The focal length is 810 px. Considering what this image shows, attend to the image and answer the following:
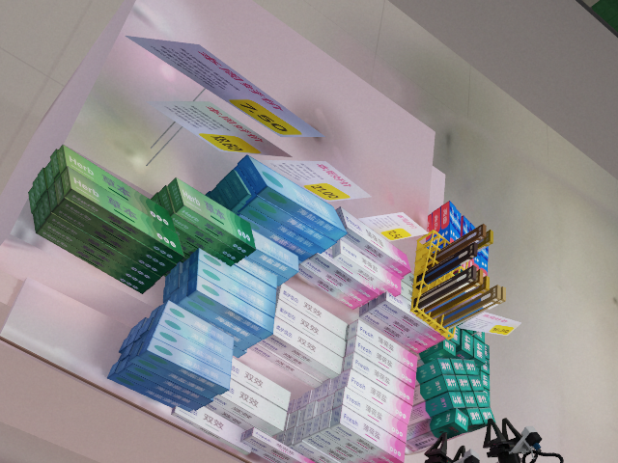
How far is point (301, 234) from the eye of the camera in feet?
6.825

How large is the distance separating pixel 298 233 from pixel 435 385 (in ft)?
1.983

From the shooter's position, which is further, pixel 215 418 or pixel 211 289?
pixel 215 418

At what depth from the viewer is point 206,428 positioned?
2149mm

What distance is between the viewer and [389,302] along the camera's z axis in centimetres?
220.2

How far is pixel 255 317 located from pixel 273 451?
1.385 feet

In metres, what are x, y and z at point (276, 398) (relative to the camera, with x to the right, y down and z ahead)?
(-0.089, 0.463, 2.232)

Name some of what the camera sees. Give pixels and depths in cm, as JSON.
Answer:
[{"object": "white carton", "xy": [267, 393], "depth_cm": 222.3}]

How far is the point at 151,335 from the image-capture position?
1957 millimetres

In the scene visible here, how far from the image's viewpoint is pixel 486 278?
2119mm

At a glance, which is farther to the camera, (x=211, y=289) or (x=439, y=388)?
(x=439, y=388)

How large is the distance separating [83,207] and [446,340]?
1.094m

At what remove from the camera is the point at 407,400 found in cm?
225.2

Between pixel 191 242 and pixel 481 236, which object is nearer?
pixel 191 242

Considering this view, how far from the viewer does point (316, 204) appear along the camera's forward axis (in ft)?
6.670

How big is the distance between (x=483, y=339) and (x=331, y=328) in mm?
495

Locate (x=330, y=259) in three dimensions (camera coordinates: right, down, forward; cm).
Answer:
(5.8, 7.6, 215.1)

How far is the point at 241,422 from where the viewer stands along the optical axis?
7.242 ft
